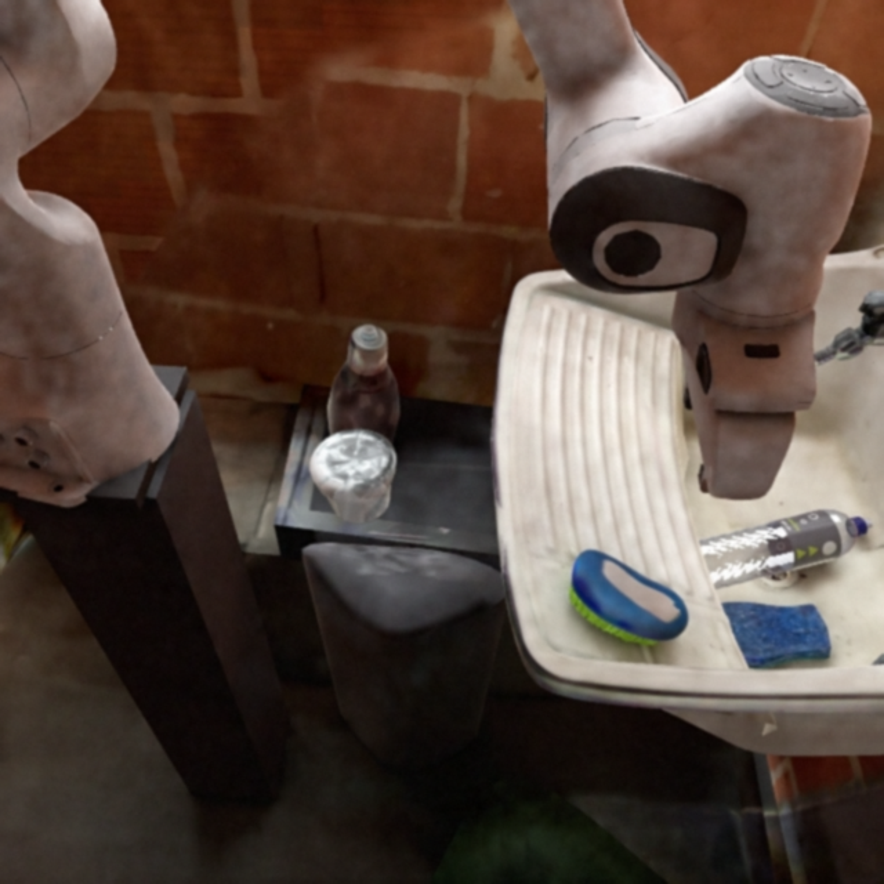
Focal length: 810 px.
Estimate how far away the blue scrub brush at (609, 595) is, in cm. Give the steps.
Physical size ≈ 10.3 cm
Edge pixels: (572, 574), (680, 634)
Size in the image = √((680 - 572)² + (634 - 574)²) = 124 px
Distance from the camera = focal length × physical size / size in the image = 810 × 10.3 / 124 = 67.3 cm
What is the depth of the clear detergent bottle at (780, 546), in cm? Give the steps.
Physical size ≈ 6.0 cm
Edge pixels: (774, 521), (787, 571)
Size in the image = √((787 - 774)² + (571 - 521)²) = 52 px
Distance from the camera = focal length × physical size / size in the image = 810 × 6.0 / 52 = 93.5 cm
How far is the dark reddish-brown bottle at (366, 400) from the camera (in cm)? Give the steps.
Physical size ≈ 9.5 cm
Edge pixels: (330, 395), (399, 405)
Size in the image = √((399 - 330)² + (405 - 395)²) = 70 px
Distance from the camera = focal length × physical size / size in the image = 810 × 9.5 / 70 = 109.9 cm
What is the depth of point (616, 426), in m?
0.880
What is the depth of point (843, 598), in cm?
94.9
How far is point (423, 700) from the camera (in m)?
1.181
